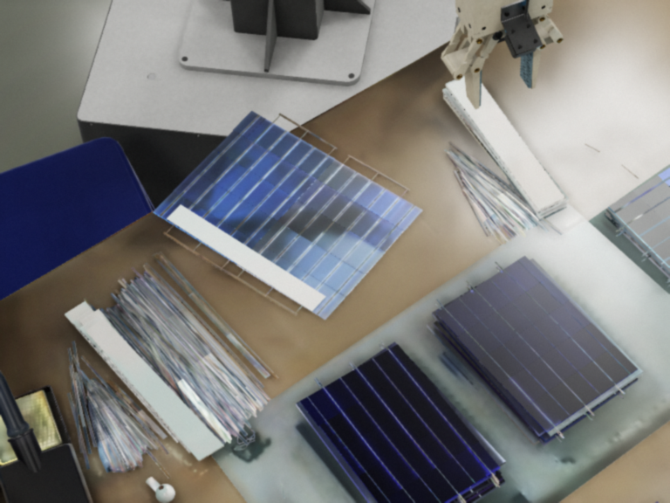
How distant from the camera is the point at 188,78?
252.0cm

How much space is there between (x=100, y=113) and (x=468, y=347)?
96.1 cm

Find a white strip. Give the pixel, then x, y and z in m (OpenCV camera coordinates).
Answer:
[491,121], at (0.159, -0.131, 1.844)

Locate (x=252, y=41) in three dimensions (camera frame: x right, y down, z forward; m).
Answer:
(-0.115, -0.293, 2.540)

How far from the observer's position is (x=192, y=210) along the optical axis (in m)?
1.82

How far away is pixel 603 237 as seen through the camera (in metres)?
1.78

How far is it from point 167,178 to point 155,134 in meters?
0.10

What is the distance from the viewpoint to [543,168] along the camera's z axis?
1812 millimetres

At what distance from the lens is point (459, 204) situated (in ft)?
5.95

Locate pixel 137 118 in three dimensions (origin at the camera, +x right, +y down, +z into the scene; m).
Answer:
(-0.269, -0.181, 2.482)

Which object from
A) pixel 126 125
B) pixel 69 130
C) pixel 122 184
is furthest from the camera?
pixel 69 130

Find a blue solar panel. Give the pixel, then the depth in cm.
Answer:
[285,197], 182.5 cm

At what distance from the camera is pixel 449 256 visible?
177.9 cm

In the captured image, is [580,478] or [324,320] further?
[324,320]

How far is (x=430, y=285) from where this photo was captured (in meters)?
1.76

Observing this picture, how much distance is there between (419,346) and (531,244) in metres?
0.16

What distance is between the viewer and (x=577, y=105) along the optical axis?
1881 millimetres

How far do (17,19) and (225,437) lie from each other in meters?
1.49

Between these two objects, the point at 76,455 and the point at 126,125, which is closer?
the point at 76,455
